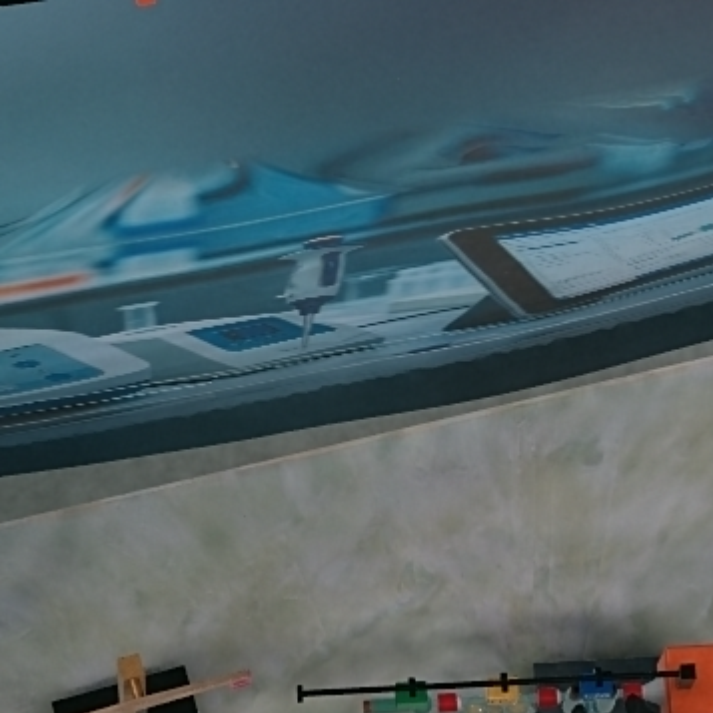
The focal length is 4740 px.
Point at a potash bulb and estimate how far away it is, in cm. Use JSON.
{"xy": [508, 704], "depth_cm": 438.9}
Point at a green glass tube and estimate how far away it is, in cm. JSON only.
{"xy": [414, 704], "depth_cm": 431.9}
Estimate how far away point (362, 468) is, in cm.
456.7
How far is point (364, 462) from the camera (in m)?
4.569
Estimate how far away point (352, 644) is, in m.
4.523
